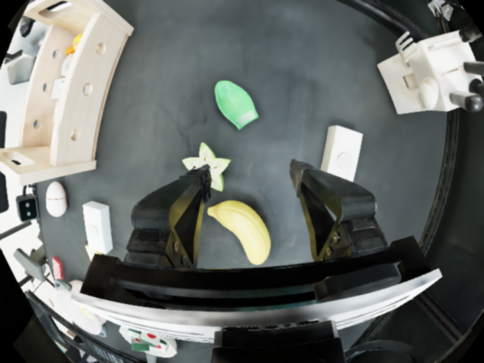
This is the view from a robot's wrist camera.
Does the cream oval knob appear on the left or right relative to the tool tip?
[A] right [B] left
A
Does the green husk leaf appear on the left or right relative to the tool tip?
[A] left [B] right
A
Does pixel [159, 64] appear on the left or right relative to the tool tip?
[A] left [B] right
A
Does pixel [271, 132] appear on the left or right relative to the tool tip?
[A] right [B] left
A
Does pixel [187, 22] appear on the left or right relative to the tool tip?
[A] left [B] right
A
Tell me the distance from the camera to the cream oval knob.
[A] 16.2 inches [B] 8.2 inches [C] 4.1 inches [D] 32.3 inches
C
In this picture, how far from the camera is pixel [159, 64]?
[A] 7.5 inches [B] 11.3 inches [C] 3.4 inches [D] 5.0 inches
A
